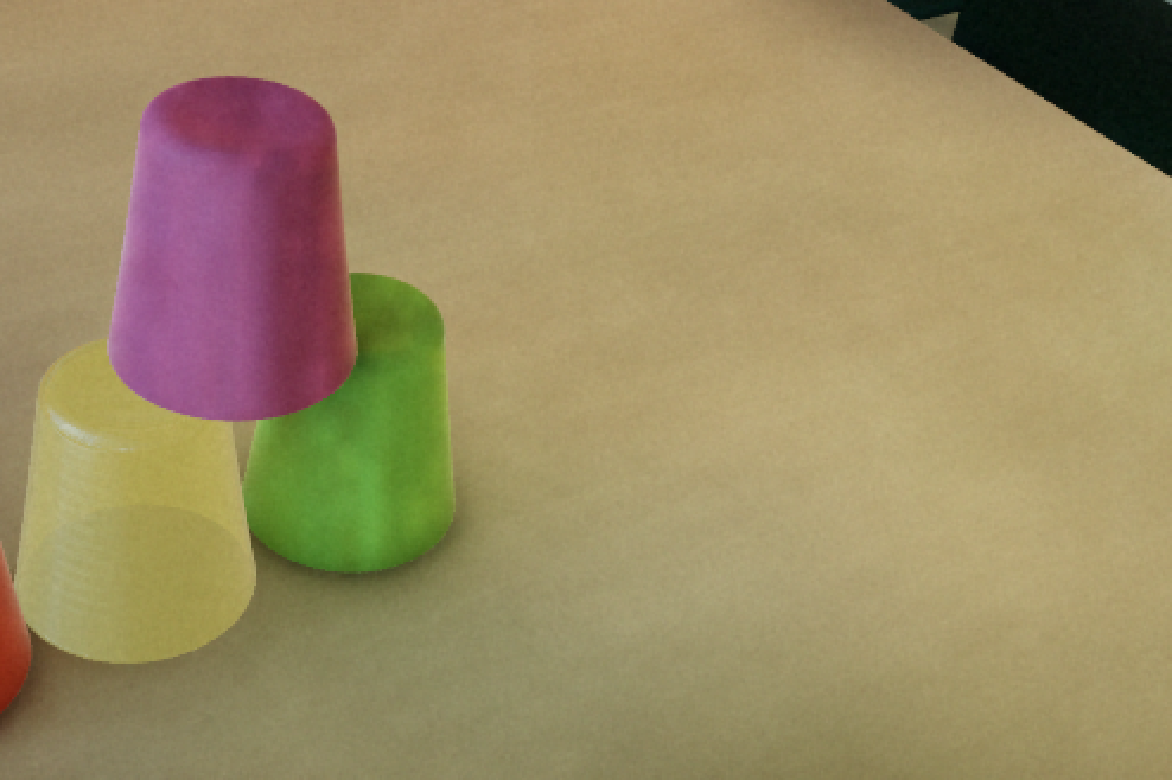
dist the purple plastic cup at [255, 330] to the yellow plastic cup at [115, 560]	9 cm
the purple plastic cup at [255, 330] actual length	10 cm
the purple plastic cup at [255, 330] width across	6 cm
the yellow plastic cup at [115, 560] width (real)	7 cm
